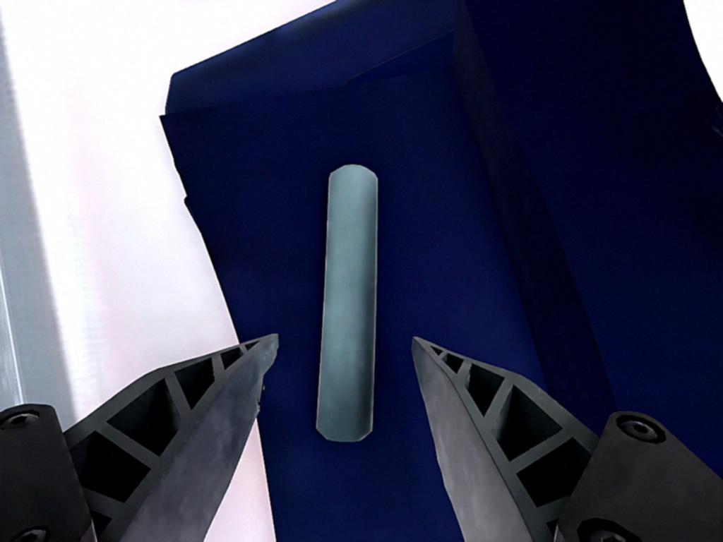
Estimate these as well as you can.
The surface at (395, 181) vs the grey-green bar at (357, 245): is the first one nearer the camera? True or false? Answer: False.
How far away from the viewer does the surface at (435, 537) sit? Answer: About 13 cm from the camera.
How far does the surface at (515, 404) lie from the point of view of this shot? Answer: Close to 8 cm.
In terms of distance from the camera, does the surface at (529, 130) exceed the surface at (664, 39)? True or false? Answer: True.
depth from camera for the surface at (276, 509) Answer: Somewhere near 13 cm.
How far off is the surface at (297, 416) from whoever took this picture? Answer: 13 cm, roughly.
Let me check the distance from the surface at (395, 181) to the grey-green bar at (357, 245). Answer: That's roughly 4 cm.
